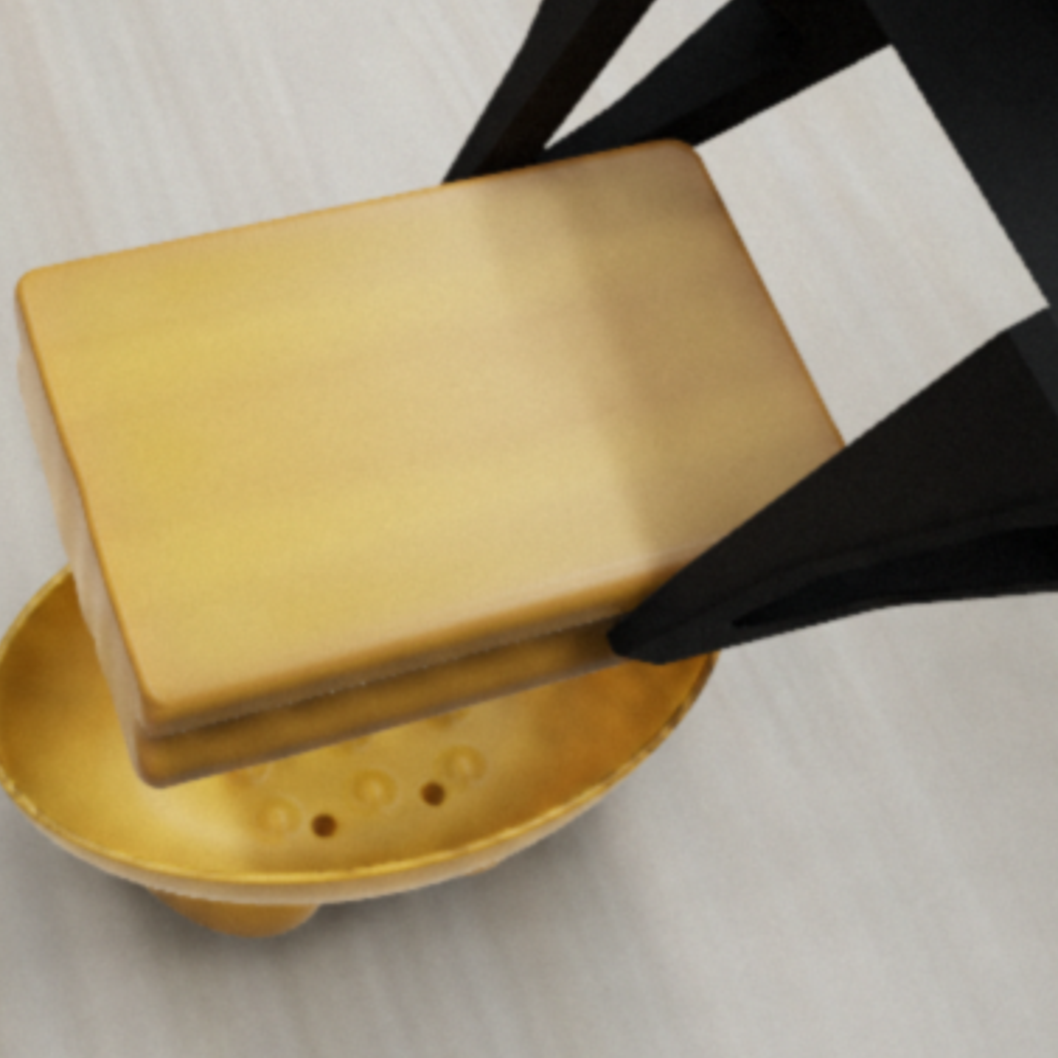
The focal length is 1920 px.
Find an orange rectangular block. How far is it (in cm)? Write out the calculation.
Position in the image: (593, 427)
Edges: (62, 540), (790, 338)
Size in the image = sqrt((790 - 62)^2 + (540 - 338)^2) = 756 px
Actual size ≈ 10.6 cm
Depth = focal length * actual size / size in the image = 1920 * 10.6 / 756 = 26.9 cm
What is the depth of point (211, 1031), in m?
0.331
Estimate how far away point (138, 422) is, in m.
0.255
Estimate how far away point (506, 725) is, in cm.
34.3
